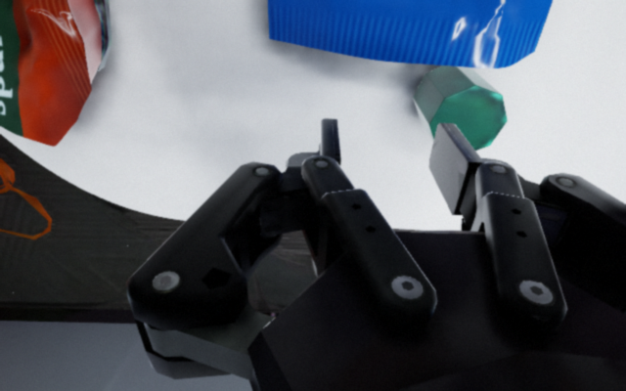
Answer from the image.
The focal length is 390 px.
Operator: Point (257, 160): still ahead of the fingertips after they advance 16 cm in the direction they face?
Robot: no
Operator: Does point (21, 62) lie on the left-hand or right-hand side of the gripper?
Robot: Left, judging by the image.
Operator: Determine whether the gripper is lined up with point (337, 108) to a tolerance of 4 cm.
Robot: yes
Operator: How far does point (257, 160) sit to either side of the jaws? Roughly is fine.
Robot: It comes to 7 cm to the left.
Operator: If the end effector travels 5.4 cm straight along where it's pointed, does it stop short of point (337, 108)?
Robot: yes
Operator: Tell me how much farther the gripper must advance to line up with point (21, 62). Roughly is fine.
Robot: Approximately 4 cm.
